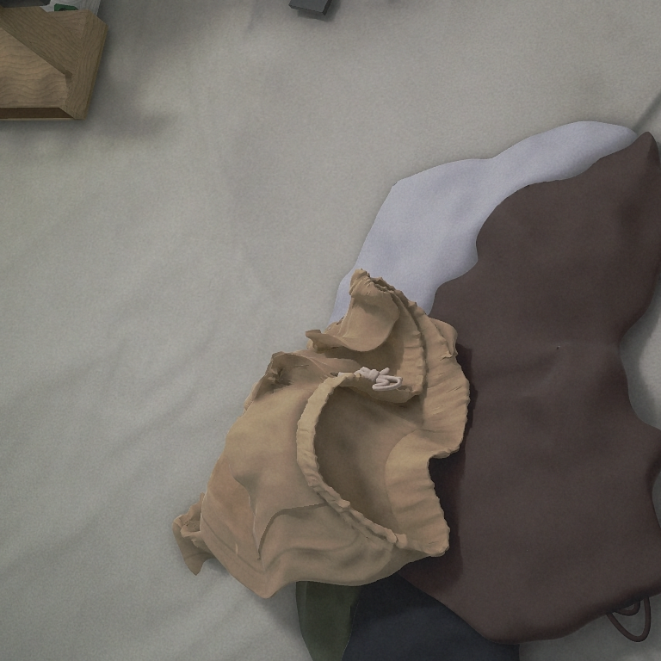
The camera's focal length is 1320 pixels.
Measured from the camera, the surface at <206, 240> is 130 cm away.
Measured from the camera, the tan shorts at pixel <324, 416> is 105 cm away.
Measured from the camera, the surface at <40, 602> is 125 cm away.
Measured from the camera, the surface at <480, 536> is 103 cm away.
